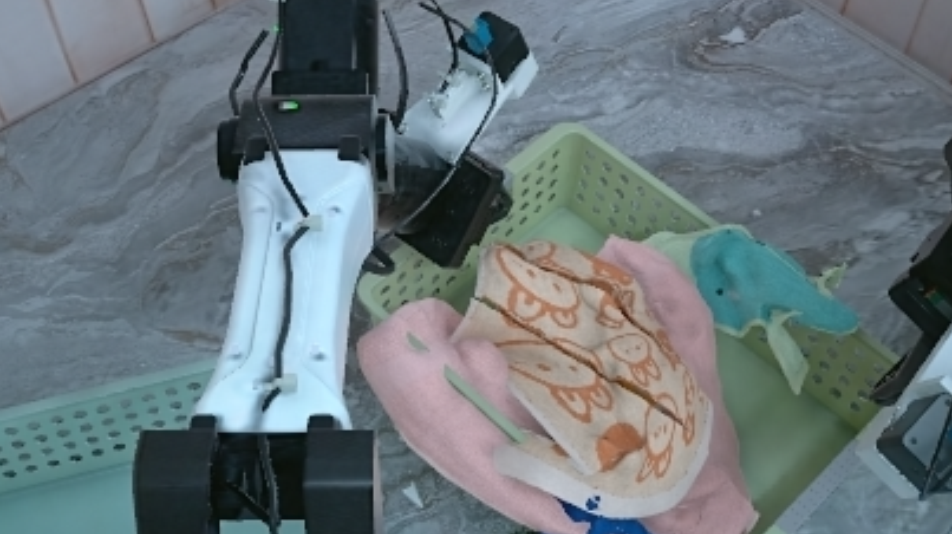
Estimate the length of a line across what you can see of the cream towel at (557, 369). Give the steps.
True span ≈ 16.4 cm
Endpoints: (458, 327), (710, 434)
Apparent span = √((710 - 458)² + (434 - 327)²) = 274 px
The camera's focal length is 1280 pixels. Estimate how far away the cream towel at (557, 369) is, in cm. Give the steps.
Distance from the camera = focal length · true span / apparent span = 1280 · 16.4 / 274 = 76.6 cm
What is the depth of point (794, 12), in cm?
108.5
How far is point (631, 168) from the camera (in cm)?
86.3
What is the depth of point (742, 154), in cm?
99.6
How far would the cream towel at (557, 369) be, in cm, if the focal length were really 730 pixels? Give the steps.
Distance from the camera = focal length · true span / apparent span = 730 · 16.4 / 274 = 43.7 cm
